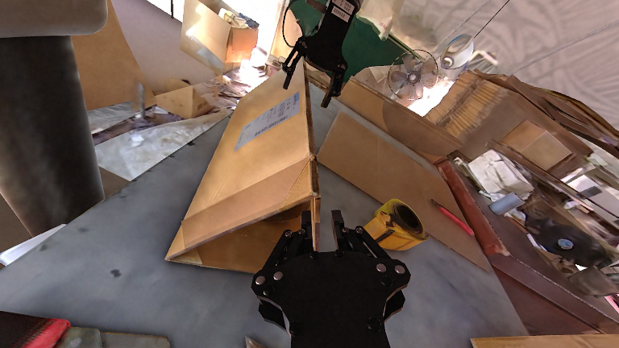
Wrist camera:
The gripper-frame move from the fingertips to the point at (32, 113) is 37.8 centimeters to the left, 6.6 centimeters up and 14.4 centimeters forward.
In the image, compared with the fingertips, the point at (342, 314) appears lower.
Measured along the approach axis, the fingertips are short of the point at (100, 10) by 19.0 centimeters.
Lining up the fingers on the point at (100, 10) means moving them 27.5 centimeters to the left and 18.7 centimeters up.
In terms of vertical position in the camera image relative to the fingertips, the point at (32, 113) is further up.
